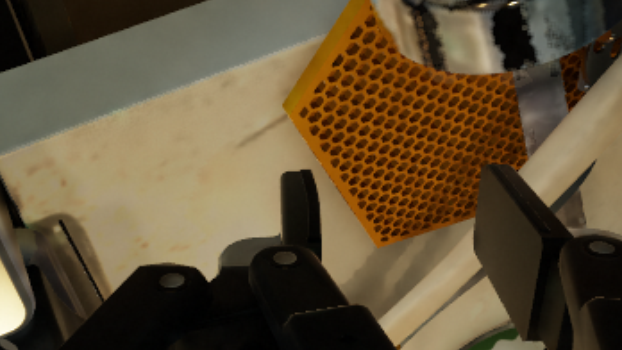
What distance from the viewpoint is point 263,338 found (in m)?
0.121

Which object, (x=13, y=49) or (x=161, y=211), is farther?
(x=13, y=49)

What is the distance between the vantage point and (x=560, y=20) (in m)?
0.169

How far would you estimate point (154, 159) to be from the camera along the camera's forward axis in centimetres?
23.9

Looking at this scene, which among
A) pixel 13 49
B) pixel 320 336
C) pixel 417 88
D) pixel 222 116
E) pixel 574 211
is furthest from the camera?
pixel 574 211

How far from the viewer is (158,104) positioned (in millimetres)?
225

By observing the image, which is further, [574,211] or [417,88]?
[574,211]

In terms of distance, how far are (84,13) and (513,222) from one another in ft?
1.033

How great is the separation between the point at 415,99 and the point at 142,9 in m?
0.208

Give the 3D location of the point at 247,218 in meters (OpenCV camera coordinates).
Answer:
(-0.024, 0.016, 0.279)

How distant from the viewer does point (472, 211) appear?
0.336 metres

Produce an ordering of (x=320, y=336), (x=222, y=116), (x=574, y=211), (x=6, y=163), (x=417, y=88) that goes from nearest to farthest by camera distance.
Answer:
(x=320, y=336), (x=6, y=163), (x=222, y=116), (x=417, y=88), (x=574, y=211)

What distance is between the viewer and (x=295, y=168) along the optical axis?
10.76 inches

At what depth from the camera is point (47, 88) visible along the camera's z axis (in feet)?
0.749

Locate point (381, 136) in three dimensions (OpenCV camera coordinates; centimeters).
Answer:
(2.5, -1.3, 27.3)

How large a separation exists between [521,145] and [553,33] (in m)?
0.155

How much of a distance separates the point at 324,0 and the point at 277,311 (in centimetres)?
16.0

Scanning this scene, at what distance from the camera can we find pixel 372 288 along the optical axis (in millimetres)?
355

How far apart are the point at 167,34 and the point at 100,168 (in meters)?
0.048

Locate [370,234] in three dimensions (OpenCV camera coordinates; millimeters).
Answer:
(24, 25, 312)

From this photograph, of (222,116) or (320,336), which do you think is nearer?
(320,336)

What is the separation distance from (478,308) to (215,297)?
32.2 cm

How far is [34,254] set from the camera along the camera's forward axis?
0.229m
